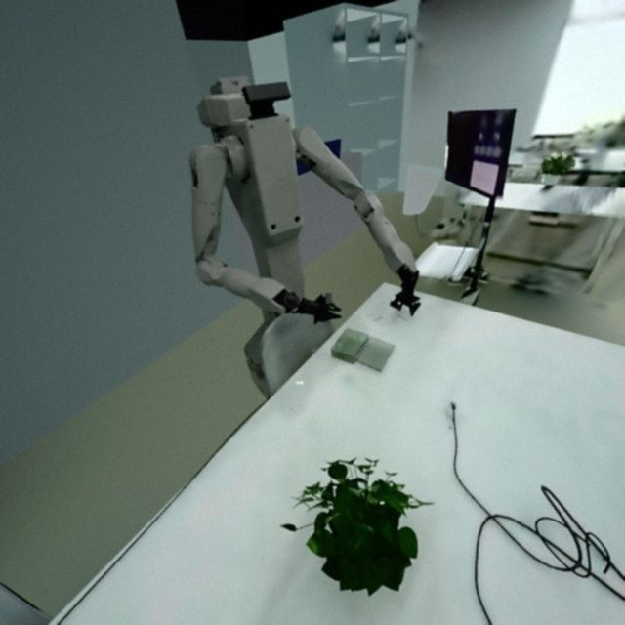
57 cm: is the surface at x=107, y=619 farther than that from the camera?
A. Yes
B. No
A

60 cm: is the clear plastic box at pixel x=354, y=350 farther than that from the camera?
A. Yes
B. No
A

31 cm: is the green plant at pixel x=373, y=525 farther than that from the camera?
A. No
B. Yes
B

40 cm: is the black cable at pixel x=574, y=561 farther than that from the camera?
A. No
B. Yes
B

